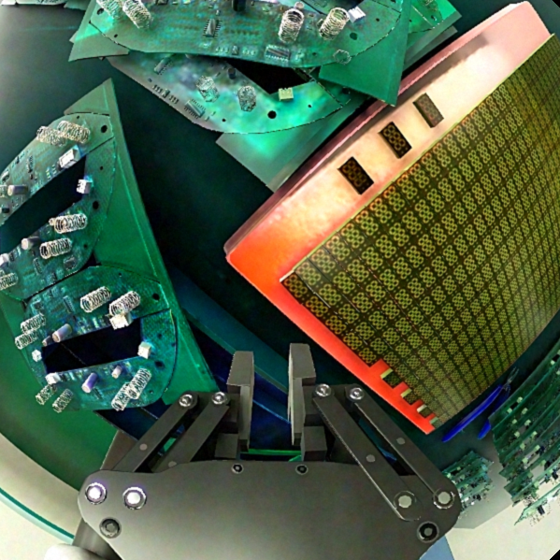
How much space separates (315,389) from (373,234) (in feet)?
0.322

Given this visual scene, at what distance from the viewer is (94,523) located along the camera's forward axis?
0.031 m

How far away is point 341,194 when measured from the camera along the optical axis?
13.9 cm

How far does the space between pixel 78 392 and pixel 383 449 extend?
0.274 metres

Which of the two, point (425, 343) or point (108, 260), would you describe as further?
point (425, 343)

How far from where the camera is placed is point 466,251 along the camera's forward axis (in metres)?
0.151

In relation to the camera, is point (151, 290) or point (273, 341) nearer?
point (151, 290)

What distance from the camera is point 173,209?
160 millimetres

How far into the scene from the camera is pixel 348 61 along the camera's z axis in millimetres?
94

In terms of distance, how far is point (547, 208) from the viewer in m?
0.141

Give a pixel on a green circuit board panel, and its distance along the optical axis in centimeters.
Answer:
(104, 306), 13.3 centimeters

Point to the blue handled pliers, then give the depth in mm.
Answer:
(504, 394), 253 mm

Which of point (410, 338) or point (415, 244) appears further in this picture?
point (410, 338)

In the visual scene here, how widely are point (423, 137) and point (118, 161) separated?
6.64 inches

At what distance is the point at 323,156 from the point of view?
132 millimetres

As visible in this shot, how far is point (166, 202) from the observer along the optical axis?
15.8 cm

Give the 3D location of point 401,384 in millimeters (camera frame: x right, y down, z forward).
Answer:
(101, 87, 198)

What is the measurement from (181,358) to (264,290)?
6.2 centimetres

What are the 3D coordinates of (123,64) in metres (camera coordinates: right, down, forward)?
(-0.085, -0.119, 0.097)
